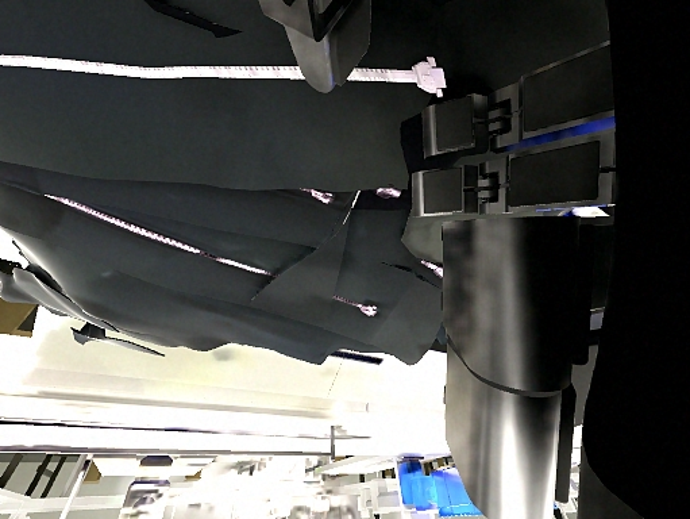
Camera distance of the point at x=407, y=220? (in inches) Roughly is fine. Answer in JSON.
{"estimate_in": 8}
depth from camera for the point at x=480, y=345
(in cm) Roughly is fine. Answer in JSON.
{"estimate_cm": 4}
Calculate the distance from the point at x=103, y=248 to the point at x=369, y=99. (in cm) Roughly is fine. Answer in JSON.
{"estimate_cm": 23}
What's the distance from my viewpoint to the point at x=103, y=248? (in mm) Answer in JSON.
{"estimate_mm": 215}
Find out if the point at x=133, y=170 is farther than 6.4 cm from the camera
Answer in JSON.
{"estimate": true}
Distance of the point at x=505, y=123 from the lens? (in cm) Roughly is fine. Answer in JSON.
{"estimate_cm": 12}
